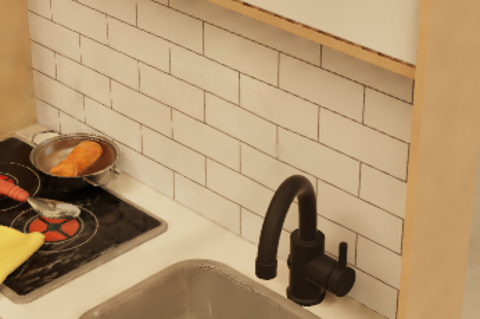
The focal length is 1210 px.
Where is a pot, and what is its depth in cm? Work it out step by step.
Location: (53, 153)
Endpoints: (29, 156), (114, 163)
Apparent span = sqrt((114 - 29)**2 + (163 - 156)**2) = 85 px
Physical span ~ 9.5 cm
Distance from the camera = focal length * physical span / apparent span = 1210 * 9.5 / 85 = 135.2 cm
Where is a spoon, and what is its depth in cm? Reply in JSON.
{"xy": [67, 212], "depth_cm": 126.5}
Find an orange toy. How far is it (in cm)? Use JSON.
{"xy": [81, 156], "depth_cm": 132.8}
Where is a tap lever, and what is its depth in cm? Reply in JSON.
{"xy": [344, 278], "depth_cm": 108.5}
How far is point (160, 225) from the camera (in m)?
1.25
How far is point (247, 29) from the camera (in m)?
1.12
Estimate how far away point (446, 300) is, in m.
1.01
